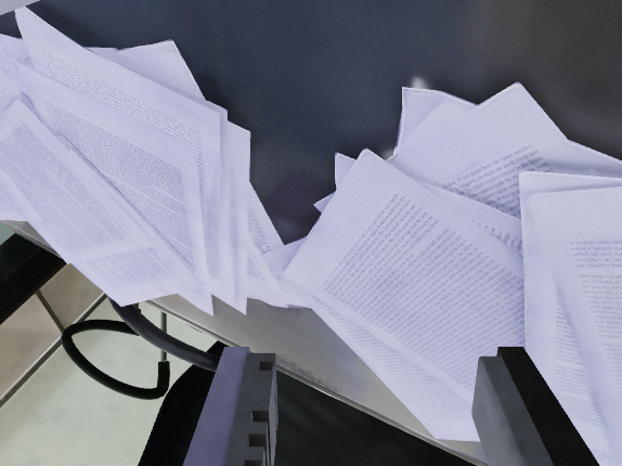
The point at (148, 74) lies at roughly 48.1 cm from the camera.
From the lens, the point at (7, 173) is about 77.8 cm away.
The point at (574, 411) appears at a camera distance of 47.7 cm.
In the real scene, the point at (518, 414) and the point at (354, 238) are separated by 40.5 cm, point to point.
